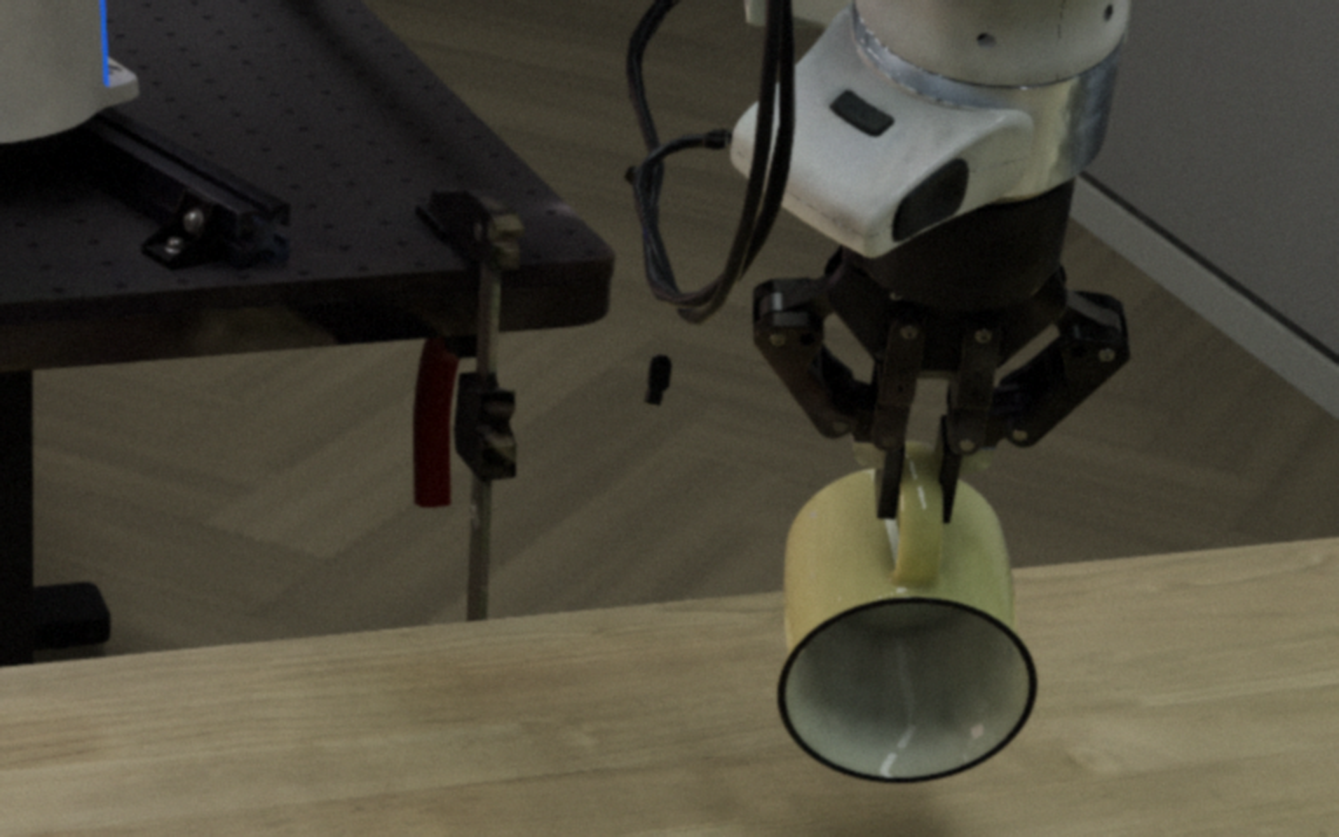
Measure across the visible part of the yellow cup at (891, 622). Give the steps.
Actual size ≈ 12.0 cm
Endpoints: (855, 472), (929, 781)
Size in the image = √((929 - 855)² + (781 - 472)²) = 318 px
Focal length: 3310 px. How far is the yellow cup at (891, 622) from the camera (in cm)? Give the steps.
Distance from the camera = focal length · actual size / size in the image = 3310 · 12.0 / 318 = 124.9 cm
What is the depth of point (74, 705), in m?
1.346
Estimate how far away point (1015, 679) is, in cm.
123.5
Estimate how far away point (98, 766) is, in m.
1.301
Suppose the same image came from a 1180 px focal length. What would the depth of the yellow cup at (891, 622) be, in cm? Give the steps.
Distance from the camera = focal length · actual size / size in the image = 1180 · 12.0 / 318 = 44.5 cm
